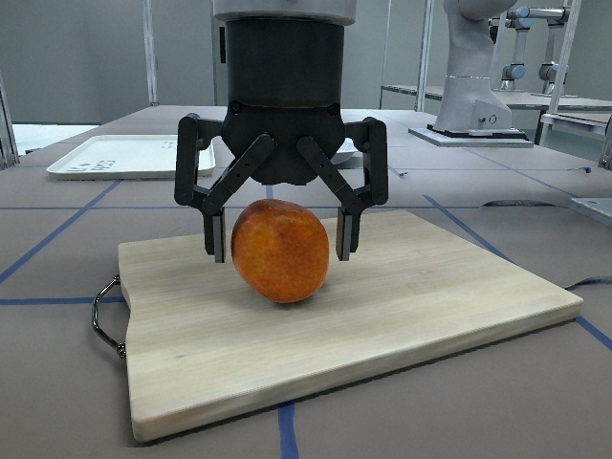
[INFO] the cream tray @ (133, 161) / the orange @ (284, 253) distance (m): 0.63
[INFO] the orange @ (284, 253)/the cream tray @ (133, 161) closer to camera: orange
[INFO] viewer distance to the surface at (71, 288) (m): 0.37
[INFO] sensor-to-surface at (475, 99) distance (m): 1.11
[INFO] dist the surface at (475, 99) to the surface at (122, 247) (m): 0.99
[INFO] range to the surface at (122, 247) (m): 0.41
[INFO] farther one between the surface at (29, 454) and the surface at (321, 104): surface at (321, 104)
